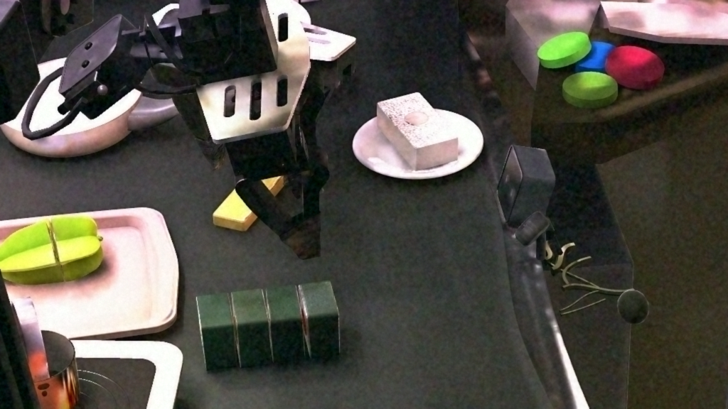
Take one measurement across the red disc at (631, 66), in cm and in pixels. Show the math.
True size ≈ 5.3 cm
Edge pixels: (606, 59), (662, 75)
Apparent size = √((662 - 606)² + (75 - 59)²) = 58 px
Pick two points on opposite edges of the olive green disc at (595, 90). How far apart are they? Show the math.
True size ≈ 5.0 cm
Edge pixels: (562, 90), (617, 90)
Apparent size = 617 - 562 = 55 px
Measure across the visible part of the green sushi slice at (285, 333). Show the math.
True size ≈ 5.1 cm
Edge pixels: (281, 286), (289, 362)
Apparent size = √((289 - 281)² + (362 - 286)²) = 76 px
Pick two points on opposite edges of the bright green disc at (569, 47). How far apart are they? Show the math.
True size ≈ 4.9 cm
Edge pixels: (539, 59), (589, 40)
Apparent size = √((589 - 539)² + (59 - 40)²) = 53 px
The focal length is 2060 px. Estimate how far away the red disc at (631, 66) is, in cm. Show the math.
Depth = focal length · true size / apparent size = 2060 · 5.3 / 58 = 188.2 cm
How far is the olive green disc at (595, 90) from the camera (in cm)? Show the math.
Depth = focal length · true size / apparent size = 2060 · 5.0 / 55 = 187.3 cm
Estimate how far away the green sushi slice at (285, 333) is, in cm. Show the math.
Depth = focal length · true size / apparent size = 2060 · 5.1 / 76 = 138.2 cm
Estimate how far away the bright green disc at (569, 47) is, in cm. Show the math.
Depth = focal length · true size / apparent size = 2060 · 4.9 / 53 = 190.5 cm
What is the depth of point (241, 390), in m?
1.342
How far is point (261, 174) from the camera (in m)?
1.159
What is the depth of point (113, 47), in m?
1.157
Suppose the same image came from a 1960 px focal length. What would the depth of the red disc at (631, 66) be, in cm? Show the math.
Depth = focal length · true size / apparent size = 1960 · 5.3 / 58 = 179.1 cm
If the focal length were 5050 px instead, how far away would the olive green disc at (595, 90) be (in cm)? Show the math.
Depth = focal length · true size / apparent size = 5050 · 5.0 / 55 = 459.1 cm
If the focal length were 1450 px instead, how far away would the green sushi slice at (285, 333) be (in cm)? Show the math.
Depth = focal length · true size / apparent size = 1450 · 5.1 / 76 = 97.3 cm
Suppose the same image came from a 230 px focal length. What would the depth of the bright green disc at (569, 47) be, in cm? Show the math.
Depth = focal length · true size / apparent size = 230 · 4.9 / 53 = 21.3 cm
